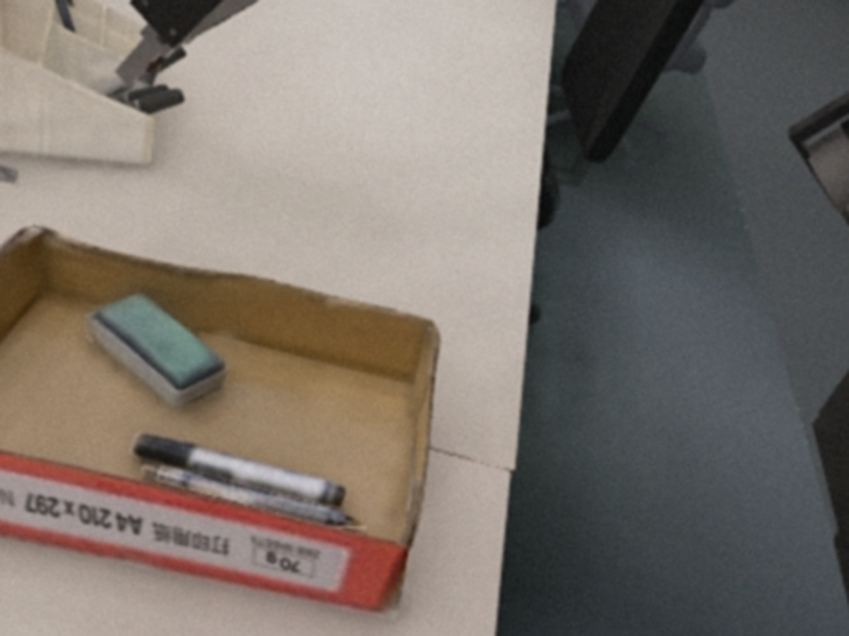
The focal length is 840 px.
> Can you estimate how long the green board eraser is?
4.2 in
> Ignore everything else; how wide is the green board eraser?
2.0 in
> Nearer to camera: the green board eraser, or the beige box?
the green board eraser
